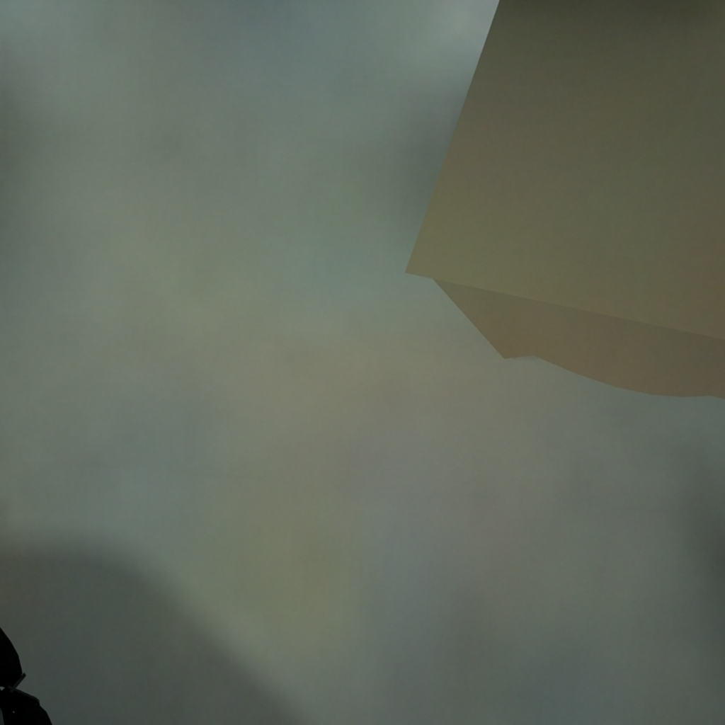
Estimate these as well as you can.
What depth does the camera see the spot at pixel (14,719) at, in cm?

The depth is 49.2 centimetres.

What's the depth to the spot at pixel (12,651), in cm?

Roughly 51.8 centimetres from the viewpoint.

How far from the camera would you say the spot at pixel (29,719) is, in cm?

Around 49.0 centimetres.

